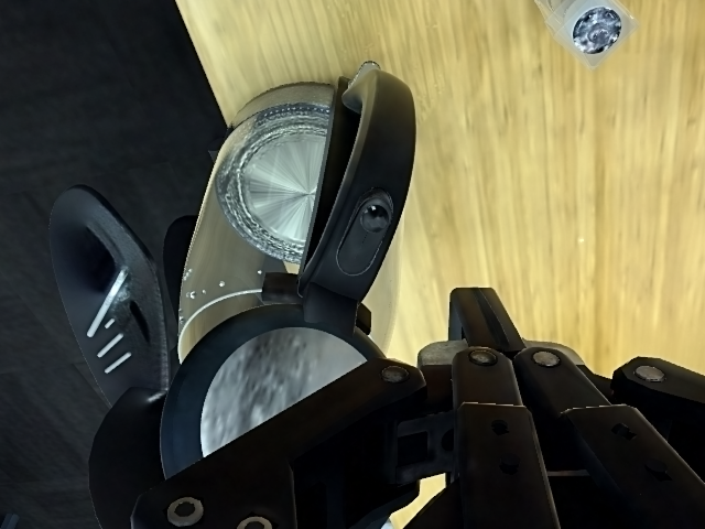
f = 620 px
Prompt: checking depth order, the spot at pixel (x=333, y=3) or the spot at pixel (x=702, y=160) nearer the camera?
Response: the spot at pixel (x=333, y=3)

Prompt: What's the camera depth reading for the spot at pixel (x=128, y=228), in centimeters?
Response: around 76.8 cm

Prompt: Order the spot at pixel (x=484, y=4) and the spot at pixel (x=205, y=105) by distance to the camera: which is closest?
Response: the spot at pixel (x=484, y=4)

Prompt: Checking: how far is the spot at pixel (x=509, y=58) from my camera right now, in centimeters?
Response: around 47.2 cm

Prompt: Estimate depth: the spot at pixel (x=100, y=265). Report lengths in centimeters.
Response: around 79.5 cm

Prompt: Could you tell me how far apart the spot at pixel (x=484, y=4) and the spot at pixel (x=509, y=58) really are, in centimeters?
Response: around 4.6 cm

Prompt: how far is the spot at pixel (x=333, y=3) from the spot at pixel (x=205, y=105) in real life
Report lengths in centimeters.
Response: around 97.9 cm

